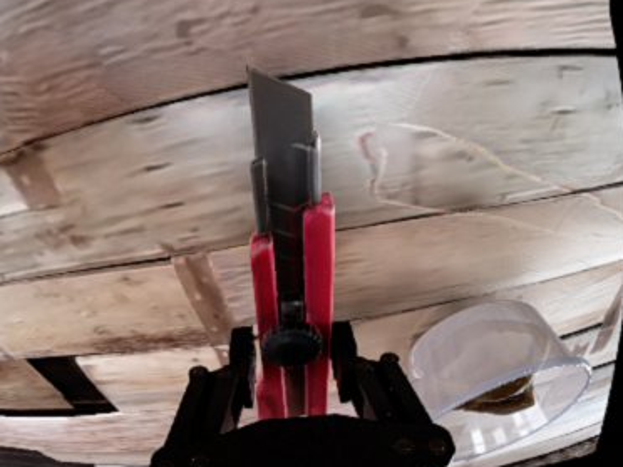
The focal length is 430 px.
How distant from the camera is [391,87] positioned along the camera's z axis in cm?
13.9

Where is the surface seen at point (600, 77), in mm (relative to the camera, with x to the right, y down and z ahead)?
(117, -62, 139)

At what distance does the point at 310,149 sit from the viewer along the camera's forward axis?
0.124 m

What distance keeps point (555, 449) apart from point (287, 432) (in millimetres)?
635

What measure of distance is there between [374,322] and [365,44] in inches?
6.35

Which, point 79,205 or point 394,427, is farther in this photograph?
point 79,205

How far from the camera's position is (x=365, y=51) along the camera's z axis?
128 mm

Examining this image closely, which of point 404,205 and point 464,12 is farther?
point 404,205

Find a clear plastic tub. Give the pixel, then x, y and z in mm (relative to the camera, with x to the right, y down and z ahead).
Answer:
(464,367), at (78, 67, 202)

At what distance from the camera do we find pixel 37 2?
0.099m

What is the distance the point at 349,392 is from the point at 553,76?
142 mm

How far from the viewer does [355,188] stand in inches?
6.59

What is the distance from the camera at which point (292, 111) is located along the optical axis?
117 mm

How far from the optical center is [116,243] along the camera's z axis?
0.579ft

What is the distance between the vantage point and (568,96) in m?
0.144

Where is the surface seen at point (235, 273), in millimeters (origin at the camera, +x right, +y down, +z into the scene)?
(-36, 19, 200)

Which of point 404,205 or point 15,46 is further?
point 404,205

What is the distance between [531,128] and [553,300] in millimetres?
155
